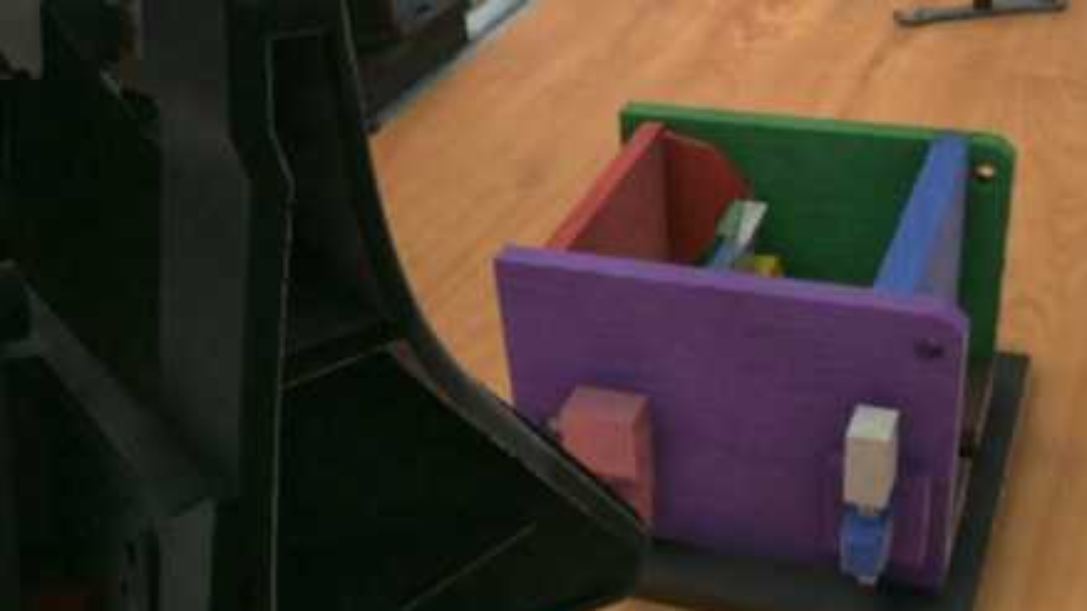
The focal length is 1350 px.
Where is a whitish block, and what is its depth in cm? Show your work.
Pixel: (869, 478)
Endpoints: (846, 460), (895, 463)
Size in the image = √((895 - 846)² + (463 - 460)²) = 49 px
True size ≈ 1.4 cm
Depth = focal length · true size / size in the image = 1350 · 1.4 / 49 = 38.6 cm
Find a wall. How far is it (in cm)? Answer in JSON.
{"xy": [936, 192], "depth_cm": 42.6}
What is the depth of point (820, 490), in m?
0.41
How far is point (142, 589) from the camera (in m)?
0.14
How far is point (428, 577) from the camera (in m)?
0.17
